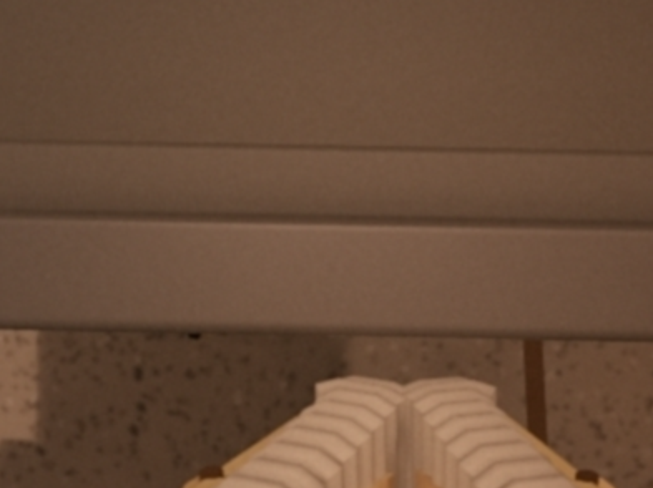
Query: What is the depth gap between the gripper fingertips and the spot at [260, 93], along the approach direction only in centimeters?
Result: 9.8 cm.
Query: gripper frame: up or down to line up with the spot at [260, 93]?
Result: Up.
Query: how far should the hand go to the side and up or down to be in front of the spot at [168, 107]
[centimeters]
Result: 6.5 cm to the left / 4.4 cm up.
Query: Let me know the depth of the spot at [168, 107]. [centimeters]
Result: 24.2 cm.
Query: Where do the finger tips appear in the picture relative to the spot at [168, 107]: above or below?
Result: Below.
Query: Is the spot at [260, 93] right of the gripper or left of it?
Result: Left.
